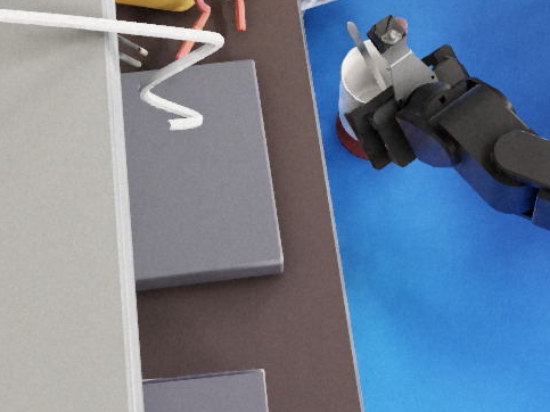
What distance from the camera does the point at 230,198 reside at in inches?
29.30

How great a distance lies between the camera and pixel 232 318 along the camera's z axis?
73.6 cm

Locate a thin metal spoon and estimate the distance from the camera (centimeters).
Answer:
(353, 32), 118.7 centimeters

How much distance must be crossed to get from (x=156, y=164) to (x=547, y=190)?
0.391 m

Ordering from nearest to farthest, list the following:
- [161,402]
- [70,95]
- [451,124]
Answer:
[70,95] → [161,402] → [451,124]

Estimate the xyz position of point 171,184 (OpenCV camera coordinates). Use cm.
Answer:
(-6.5, -1.3, 74.8)

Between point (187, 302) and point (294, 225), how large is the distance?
0.084 metres

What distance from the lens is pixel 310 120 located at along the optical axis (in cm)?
79.1

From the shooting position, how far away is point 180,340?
0.731 metres

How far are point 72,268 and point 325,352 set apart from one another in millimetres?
248

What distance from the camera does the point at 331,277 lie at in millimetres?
747

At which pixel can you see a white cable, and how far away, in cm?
[22,18], 53.7 cm

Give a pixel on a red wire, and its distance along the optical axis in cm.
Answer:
(239, 0), 80.7 cm

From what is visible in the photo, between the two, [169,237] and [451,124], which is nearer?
[169,237]

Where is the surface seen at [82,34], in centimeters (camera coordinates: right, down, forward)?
(-9.1, -8.1, 56.4)

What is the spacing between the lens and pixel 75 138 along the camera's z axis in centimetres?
54.3

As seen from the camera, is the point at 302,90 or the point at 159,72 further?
the point at 302,90

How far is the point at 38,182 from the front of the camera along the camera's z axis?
536 mm

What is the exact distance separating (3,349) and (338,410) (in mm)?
263

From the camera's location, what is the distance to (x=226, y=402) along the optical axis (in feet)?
1.947
